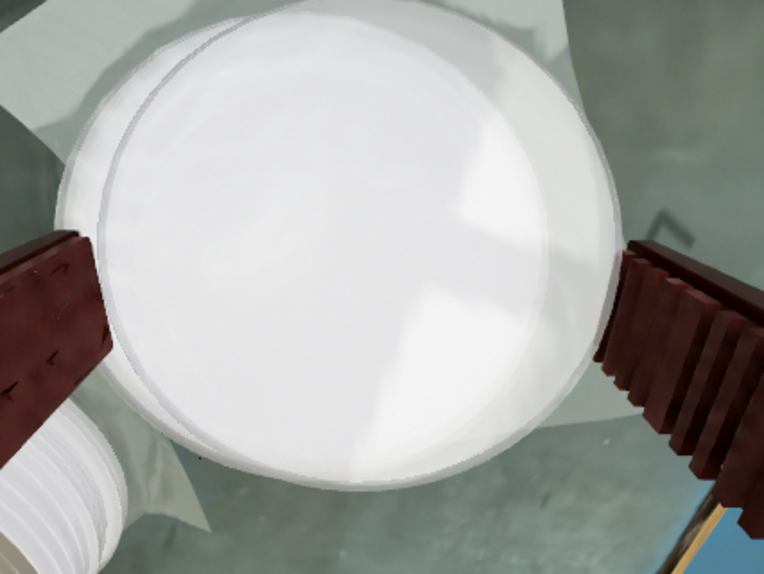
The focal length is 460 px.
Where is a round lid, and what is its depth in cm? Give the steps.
Location: (289, 316)
Endpoints: (97, 245), (621, 245)
Apparent span = 621 - 97 = 524 px
Actual span ≈ 8.1 cm
Distance = focal length × actual span / apparent span = 460 × 8.1 / 524 = 7.1 cm
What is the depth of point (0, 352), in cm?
5.5
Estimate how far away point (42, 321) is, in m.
0.062
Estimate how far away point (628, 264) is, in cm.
7.2
